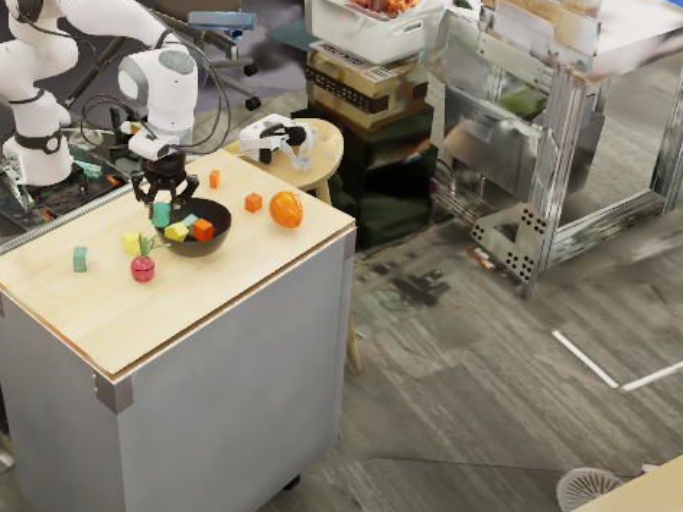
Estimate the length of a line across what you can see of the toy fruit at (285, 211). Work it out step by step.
Actual span: about 8.6 cm
Endpoints: (285, 190), (285, 228)
Span in pixels = 228 - 190 = 38 px
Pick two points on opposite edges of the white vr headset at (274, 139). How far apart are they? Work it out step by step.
Actual span: about 20.2 cm
Endpoints: (241, 131), (310, 149)
Span in pixels = sqrt((310 - 241)^2 + (149 - 131)^2) = 71 px
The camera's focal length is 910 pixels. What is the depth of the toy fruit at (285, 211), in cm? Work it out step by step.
Depth = focal length * actual span / span in pixels = 910 * 8.6 / 38 = 205.9 cm
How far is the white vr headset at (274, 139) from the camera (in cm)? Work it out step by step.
Depth = focal length * actual span / span in pixels = 910 * 20.2 / 71 = 258.9 cm
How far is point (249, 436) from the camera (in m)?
2.108
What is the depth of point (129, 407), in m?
1.727
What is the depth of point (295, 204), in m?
2.020
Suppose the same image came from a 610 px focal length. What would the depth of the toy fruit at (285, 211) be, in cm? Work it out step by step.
Depth = focal length * actual span / span in pixels = 610 * 8.6 / 38 = 138.1 cm
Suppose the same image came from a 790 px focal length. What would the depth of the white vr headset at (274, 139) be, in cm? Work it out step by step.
Depth = focal length * actual span / span in pixels = 790 * 20.2 / 71 = 224.8 cm
